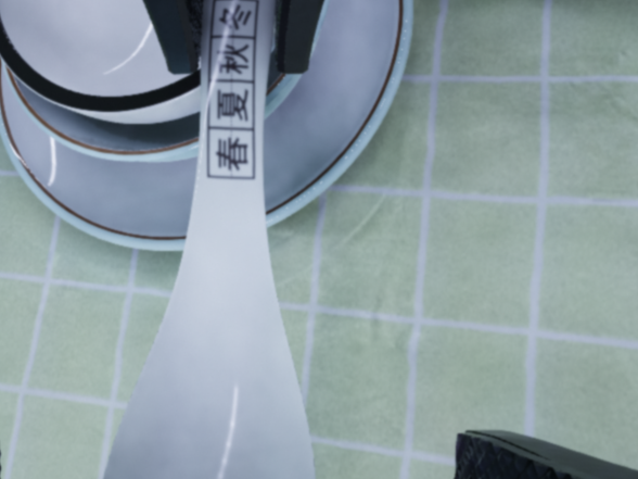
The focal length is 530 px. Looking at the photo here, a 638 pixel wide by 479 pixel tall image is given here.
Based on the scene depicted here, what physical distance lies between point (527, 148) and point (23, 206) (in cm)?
21.2

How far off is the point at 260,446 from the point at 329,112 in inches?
5.47

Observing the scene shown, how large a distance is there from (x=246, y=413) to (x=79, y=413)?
5.42 inches

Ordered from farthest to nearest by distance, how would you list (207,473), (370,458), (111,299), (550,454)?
1. (111,299)
2. (370,458)
3. (207,473)
4. (550,454)

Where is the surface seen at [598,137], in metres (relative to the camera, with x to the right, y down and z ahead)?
(0.097, -0.036, 0.200)

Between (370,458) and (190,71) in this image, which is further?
(370,458)

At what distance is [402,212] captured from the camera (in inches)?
8.08

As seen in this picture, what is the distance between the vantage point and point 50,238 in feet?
0.740

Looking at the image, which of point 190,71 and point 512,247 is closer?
point 190,71

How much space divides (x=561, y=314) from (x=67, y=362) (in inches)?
7.56

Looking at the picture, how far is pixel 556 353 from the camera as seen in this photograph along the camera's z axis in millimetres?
192

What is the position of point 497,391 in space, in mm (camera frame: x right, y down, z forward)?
(61, 53, 192)

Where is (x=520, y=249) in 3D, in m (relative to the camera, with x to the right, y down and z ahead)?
(0.071, 0.004, 0.198)

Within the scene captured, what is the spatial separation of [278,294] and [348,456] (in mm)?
64

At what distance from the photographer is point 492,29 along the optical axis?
0.217m

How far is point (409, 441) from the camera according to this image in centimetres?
19.3

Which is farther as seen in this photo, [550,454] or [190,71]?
[190,71]

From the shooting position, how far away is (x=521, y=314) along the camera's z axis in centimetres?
19.6

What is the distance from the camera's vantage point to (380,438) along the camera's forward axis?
0.636 ft

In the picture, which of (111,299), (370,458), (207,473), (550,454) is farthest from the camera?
(111,299)

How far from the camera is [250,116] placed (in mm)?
112

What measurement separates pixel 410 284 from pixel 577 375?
62 mm

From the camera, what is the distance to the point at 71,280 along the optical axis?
0.727 feet
